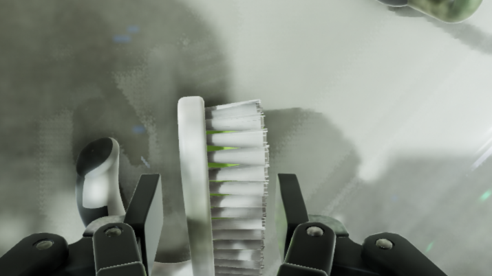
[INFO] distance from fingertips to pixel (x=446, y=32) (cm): 11.1
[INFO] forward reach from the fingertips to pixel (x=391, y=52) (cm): 2.6
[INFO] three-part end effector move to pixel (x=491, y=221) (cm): 11.1 to the right, 1.5 down, 0.6 forward
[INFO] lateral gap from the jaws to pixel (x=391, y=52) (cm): 6.8 to the right
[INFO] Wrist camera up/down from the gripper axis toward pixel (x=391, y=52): up
